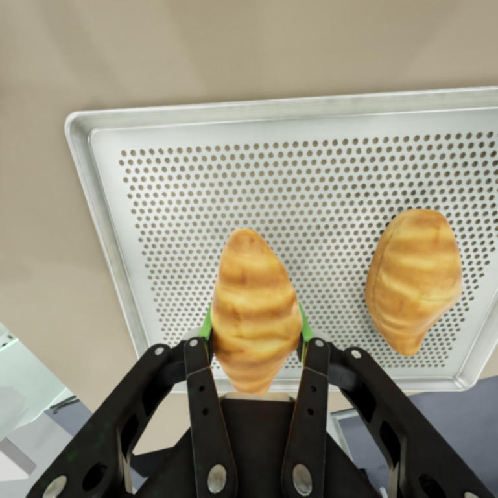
The sideways correction needed to align the end effector with the silver perforated metal tray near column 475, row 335 is 258 millimetres right.
In this image, the depth of the silver perforated metal tray is roughly 197 millimetres.
